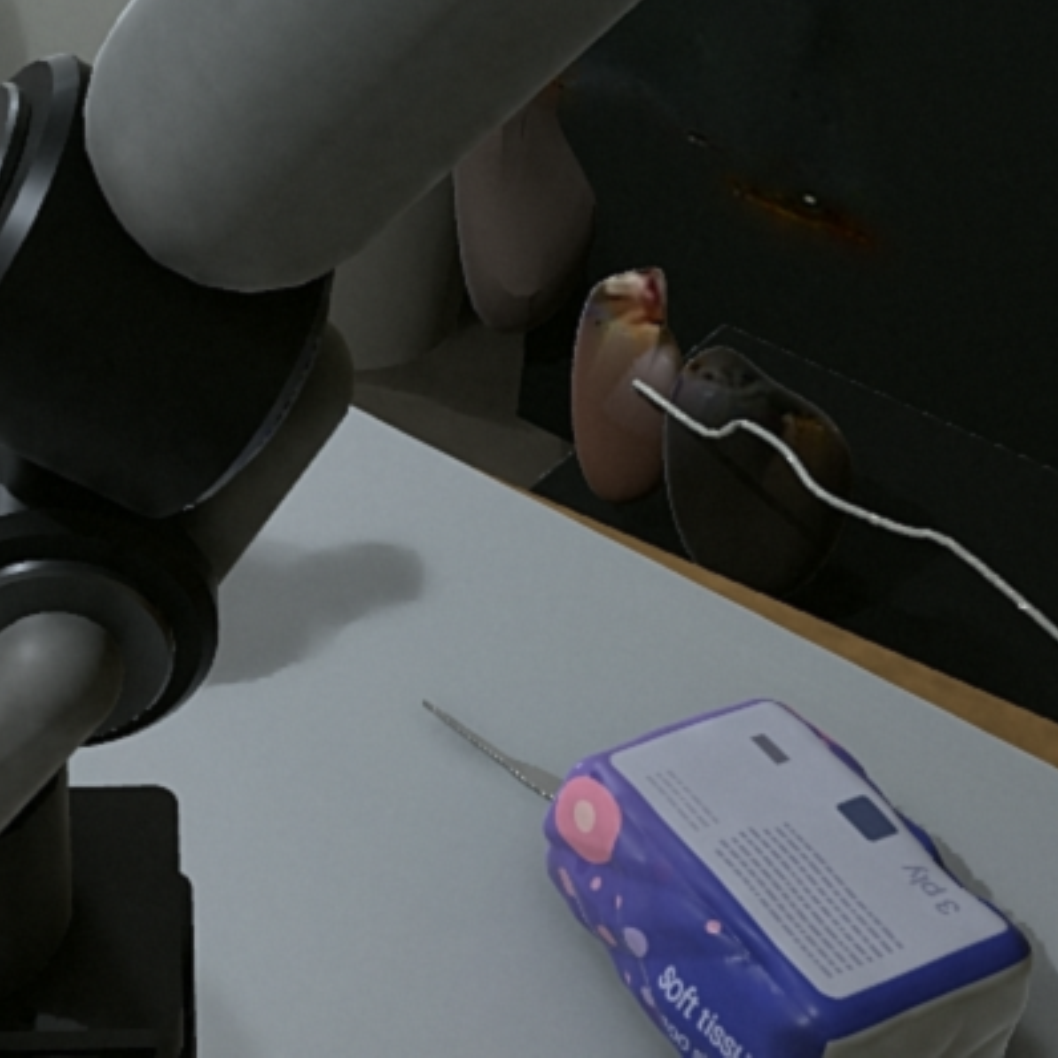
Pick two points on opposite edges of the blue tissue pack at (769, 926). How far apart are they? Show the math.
Real size ≈ 9.5 cm
Edge pixels: (661, 1030), (895, 808)
Size in the image = √((895 - 661)² + (1030 - 808)²) = 323 px
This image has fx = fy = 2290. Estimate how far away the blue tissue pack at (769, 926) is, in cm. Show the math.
Depth = focal length · real size / size in the image = 2290 · 9.5 / 323 = 67.4 cm
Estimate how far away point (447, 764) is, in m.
0.756
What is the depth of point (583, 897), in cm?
67.7
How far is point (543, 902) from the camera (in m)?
0.709
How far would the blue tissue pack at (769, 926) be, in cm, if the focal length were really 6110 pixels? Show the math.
Depth = focal length · real size / size in the image = 6110 · 9.5 / 323 = 179.7 cm
